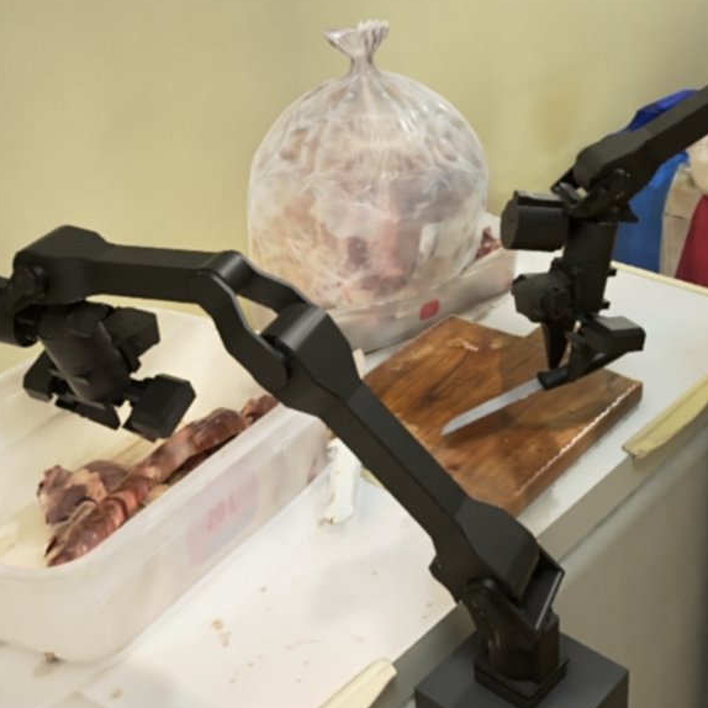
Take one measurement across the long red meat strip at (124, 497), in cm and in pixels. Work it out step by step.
True span ≈ 24.2 cm
Endpoints: (60, 549), (236, 410)
Apparent span = √((236 - 60)² + (549 - 410)²) = 224 px
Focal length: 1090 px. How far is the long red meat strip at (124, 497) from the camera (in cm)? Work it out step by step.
Depth = focal length · true span / apparent span = 1090 · 24.2 / 224 = 117.8 cm
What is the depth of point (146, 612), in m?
1.069
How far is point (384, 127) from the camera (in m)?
1.366
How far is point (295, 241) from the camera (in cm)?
142.5
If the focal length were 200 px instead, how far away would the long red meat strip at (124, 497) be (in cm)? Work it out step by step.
Depth = focal length · true span / apparent span = 200 · 24.2 / 224 = 21.6 cm
